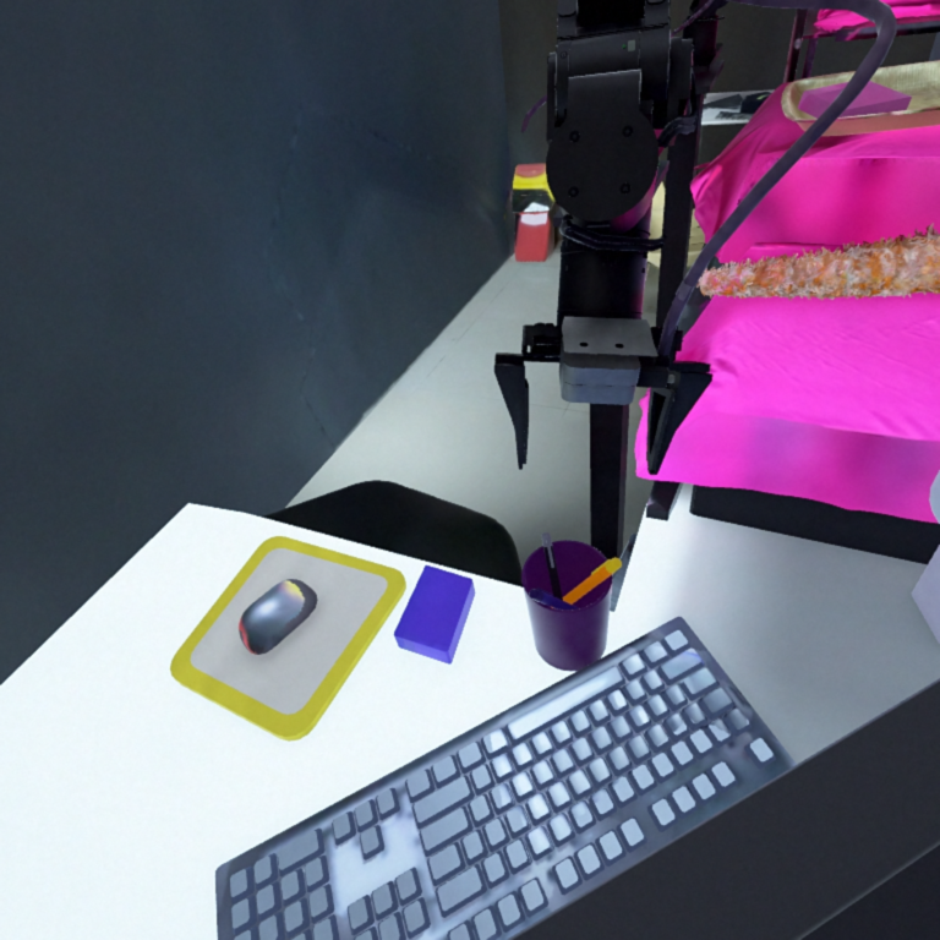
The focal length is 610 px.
| required jaw opening for the computer mouse seen at x=271, y=618 | 5.1 centimeters |
| camera range to the orange shaggy duster seen at x=876, y=260 | 68.5 centimeters |
